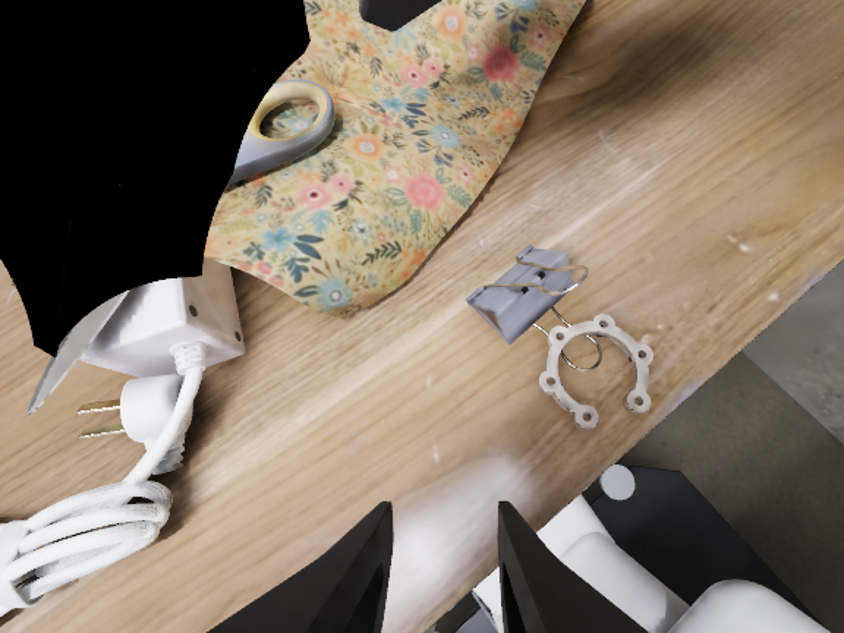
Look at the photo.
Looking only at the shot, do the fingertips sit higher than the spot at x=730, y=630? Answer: Yes.
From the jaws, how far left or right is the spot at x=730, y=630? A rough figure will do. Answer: Maybe 22 centimeters right.
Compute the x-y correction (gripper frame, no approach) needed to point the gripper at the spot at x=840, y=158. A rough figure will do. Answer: It's 24 centimeters right and 11 centimeters up in the gripper's frame.
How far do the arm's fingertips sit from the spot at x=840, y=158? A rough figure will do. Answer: approx 32 centimeters
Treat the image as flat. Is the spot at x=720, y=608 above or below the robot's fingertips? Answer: In the image, the spot at x=720, y=608 is below the robot's fingertips.
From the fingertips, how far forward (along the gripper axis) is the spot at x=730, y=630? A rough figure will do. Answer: 17 centimeters from the fingertips.
